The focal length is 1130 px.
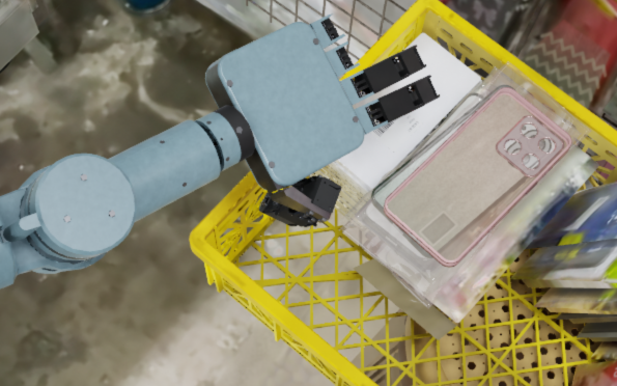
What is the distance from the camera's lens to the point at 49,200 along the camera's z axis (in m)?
0.68

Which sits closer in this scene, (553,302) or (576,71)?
(553,302)

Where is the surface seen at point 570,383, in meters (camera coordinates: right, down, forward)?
(0.245, 0.178, 1.060)

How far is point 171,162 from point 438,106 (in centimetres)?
35.1

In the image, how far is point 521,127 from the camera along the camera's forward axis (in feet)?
3.29

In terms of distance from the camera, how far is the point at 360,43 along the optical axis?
172.7 cm

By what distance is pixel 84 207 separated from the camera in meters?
0.69

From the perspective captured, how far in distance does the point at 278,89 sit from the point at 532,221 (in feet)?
1.03

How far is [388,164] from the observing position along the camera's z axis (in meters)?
1.04

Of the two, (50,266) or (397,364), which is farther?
(397,364)

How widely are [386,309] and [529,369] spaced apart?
0.14 metres

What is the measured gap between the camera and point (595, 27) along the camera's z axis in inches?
43.22

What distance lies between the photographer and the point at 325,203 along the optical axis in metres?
0.84

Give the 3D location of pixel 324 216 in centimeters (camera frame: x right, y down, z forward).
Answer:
(1.2, 1.7, 84.3)

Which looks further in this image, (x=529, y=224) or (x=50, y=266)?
(x=529, y=224)

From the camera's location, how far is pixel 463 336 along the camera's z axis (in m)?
1.06

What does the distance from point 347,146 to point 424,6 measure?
0.855ft
